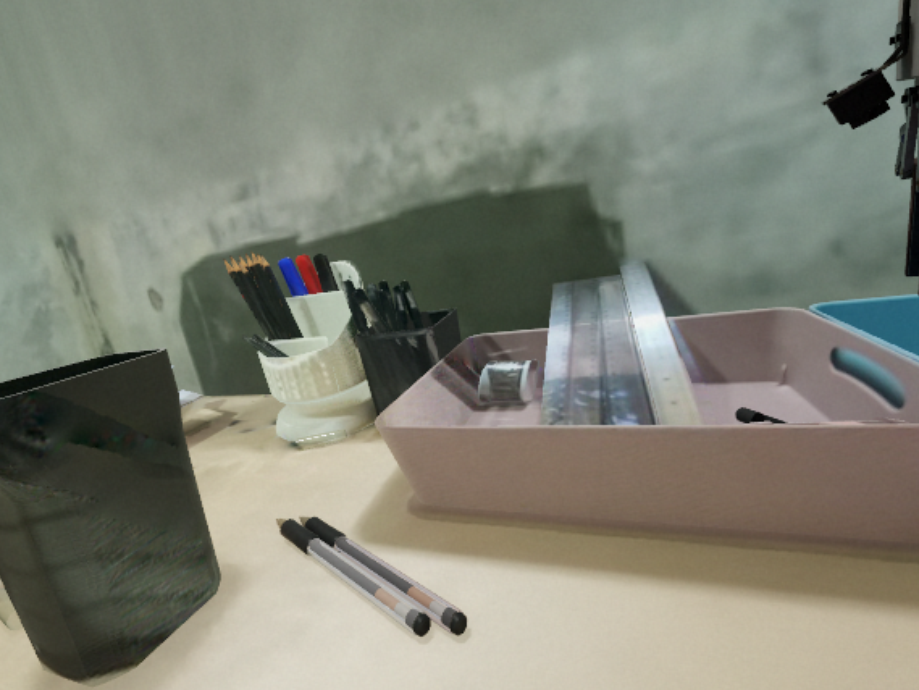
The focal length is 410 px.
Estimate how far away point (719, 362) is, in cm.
37.6
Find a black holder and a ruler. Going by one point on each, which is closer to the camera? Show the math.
Black holder: pixel (113, 511), depth ~ 19.2 cm
Ruler: pixel (624, 404), depth ~ 30.1 cm
Depths: 19.2 < 30.1
Answer: black holder
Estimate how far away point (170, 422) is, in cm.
21.9
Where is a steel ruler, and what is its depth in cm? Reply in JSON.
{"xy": [653, 325], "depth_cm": 38.1}
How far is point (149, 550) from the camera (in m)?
0.204
